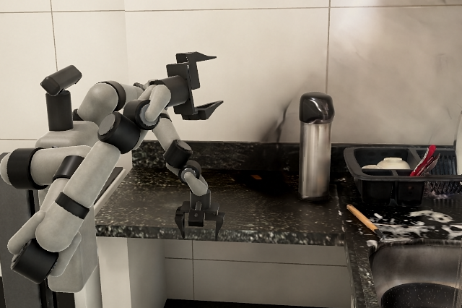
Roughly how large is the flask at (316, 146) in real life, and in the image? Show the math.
Real size ≈ 36.5 cm
Opposite edges: (316, 200), (317, 91)
Size in the image = √((317 - 316)² + (200 - 91)²) = 109 px
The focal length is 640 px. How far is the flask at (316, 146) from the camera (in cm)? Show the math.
Depth = focal length × real size / size in the image = 640 × 36.5 / 109 = 214.3 cm
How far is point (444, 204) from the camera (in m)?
2.09
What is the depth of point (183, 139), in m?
2.52
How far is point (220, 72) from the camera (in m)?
2.41
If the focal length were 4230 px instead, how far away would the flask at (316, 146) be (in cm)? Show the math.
Depth = focal length × real size / size in the image = 4230 × 36.5 / 109 = 1416.5 cm
